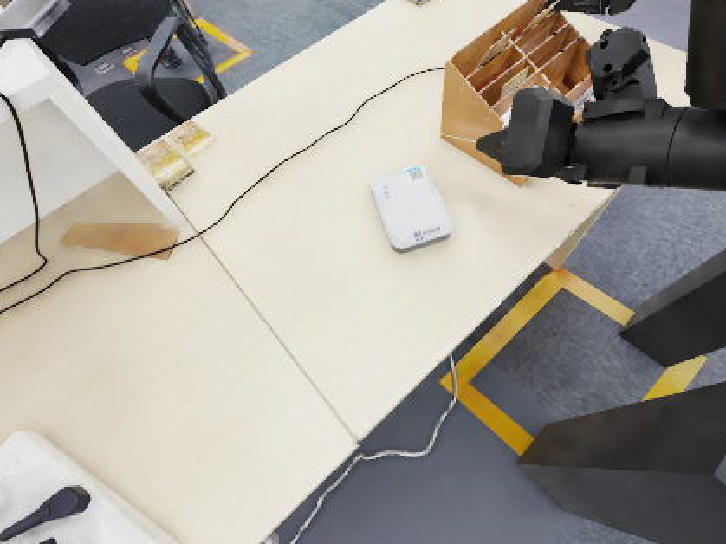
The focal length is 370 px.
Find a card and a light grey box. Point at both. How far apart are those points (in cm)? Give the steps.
Card: pixel (194, 146), depth ≈ 63.5 cm
Light grey box: pixel (416, 210), depth ≈ 49.2 cm
Gap in the image plane ≈ 38.3 cm
Depth gap = 63.5 - 49.2 = 14.3 cm
Total distance = √(gap in the image plane² + depth gap²) = √(38.3² + 14.3²) = 40.9 cm
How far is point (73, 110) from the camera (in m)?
0.376
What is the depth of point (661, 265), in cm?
119.7
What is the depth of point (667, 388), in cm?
102.5
